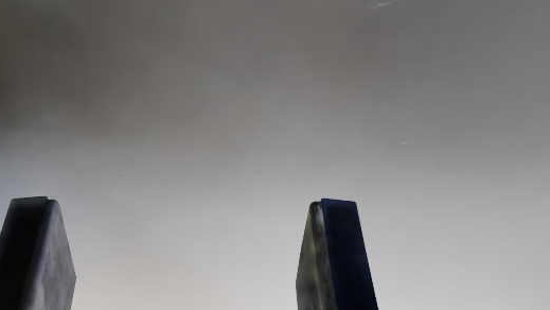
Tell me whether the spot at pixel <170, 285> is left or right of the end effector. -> left
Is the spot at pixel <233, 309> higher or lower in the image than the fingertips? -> lower
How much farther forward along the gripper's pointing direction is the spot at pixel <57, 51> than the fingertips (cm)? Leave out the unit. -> 12.9
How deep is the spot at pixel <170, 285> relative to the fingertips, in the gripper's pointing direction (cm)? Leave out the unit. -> 18.6
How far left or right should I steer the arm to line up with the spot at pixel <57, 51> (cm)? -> left 5.1
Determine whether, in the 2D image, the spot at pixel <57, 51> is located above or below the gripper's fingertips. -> above
